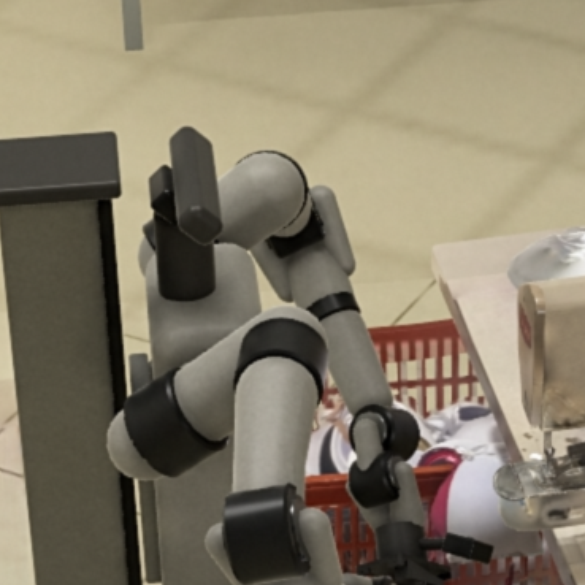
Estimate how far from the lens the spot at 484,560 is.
3.51 m.
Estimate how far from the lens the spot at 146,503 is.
3.36 m.
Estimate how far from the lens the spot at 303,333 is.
3.11 m.
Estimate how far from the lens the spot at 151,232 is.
3.42 m.
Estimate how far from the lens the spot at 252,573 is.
2.93 m.
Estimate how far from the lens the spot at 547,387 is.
3.30 m.
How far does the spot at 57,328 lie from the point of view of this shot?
3.25 m.
